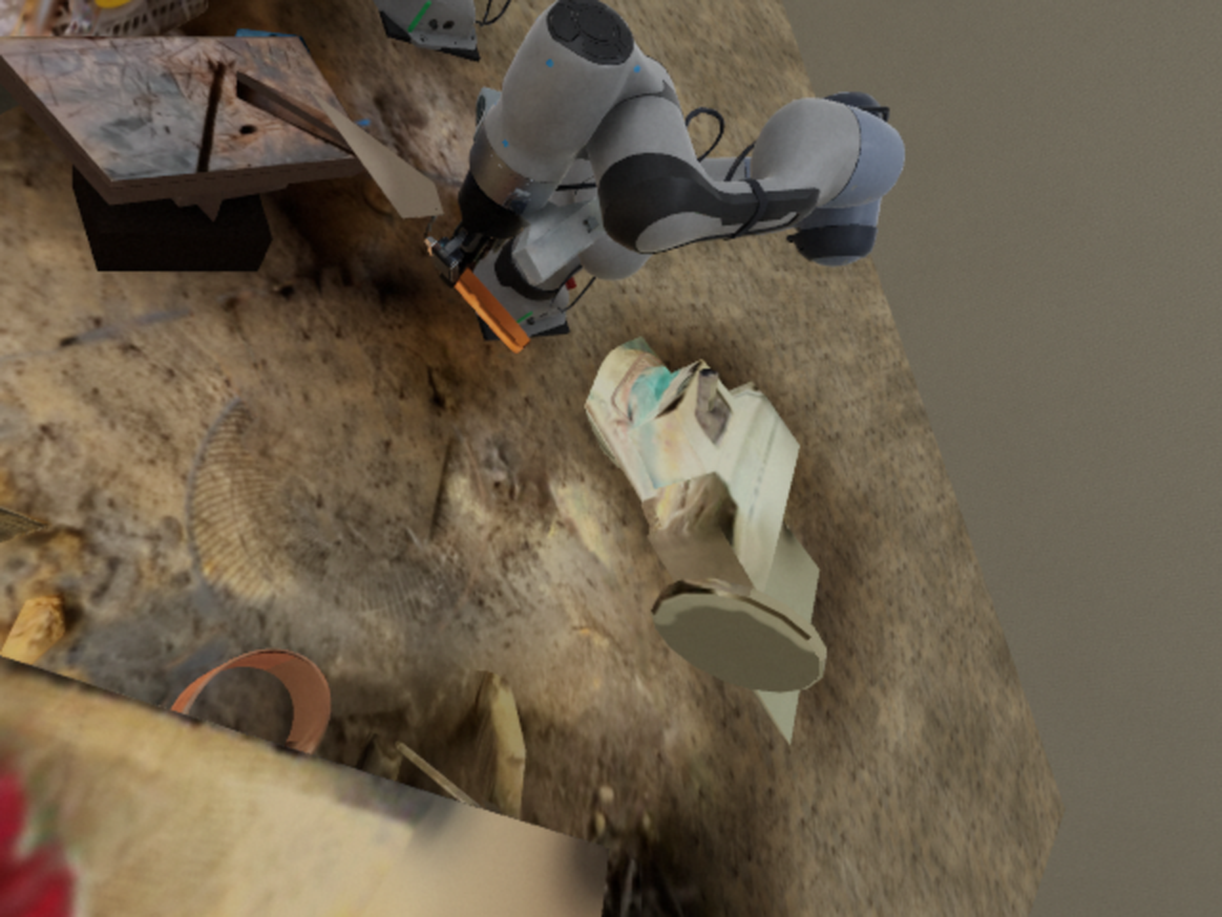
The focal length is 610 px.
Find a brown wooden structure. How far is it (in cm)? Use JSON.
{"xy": [178, 193], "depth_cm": 68.3}
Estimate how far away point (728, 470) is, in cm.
93.0
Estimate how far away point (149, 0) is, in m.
0.769
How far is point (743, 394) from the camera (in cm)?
103.9
